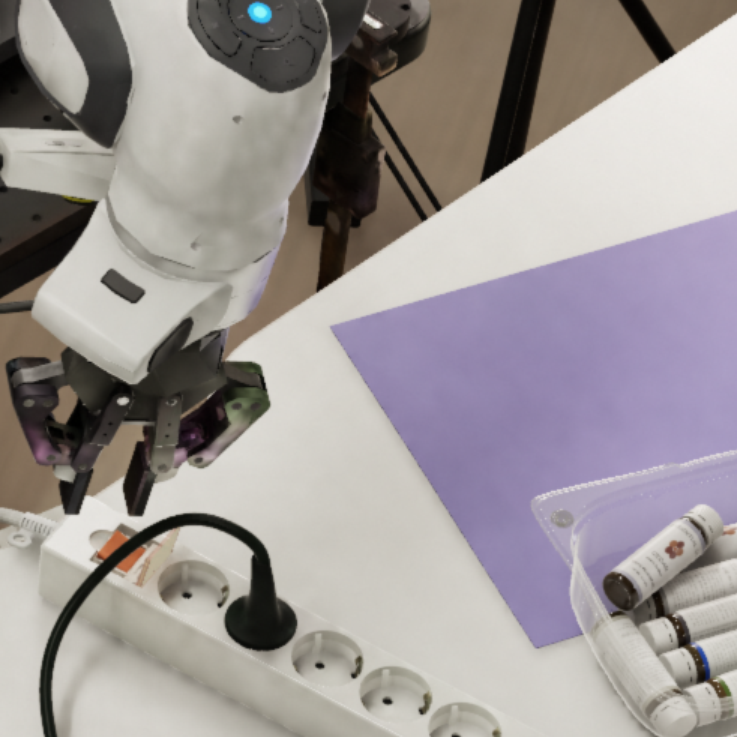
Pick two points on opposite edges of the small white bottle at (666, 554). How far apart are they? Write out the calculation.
Physical size: about 7.9 cm
Endpoints: (609, 600), (717, 514)
Apparent size = sqrt((717 - 609)^2 + (600 - 514)^2) = 138 px
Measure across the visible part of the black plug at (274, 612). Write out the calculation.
Physical size: about 3.3 cm
Endpoints: (241, 597), (296, 623)
Apparent size = sqrt((296 - 241)^2 + (623 - 597)^2) = 61 px
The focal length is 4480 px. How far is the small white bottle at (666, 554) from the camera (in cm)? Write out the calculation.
Distance from the camera = focal length * physical size / apparent size = 4480 * 7.9 / 138 = 256.5 cm
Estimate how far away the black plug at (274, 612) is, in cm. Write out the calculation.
Distance from the camera = focal length * physical size / apparent size = 4480 * 3.3 / 61 = 242.4 cm
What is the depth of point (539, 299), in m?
2.623
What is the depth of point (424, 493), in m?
2.521
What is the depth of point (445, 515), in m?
2.510
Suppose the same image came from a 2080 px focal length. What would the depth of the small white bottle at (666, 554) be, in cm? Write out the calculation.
Distance from the camera = focal length * physical size / apparent size = 2080 * 7.9 / 138 = 119.1 cm
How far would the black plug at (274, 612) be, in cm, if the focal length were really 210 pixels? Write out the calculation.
Distance from the camera = focal length * physical size / apparent size = 210 * 3.3 / 61 = 11.4 cm
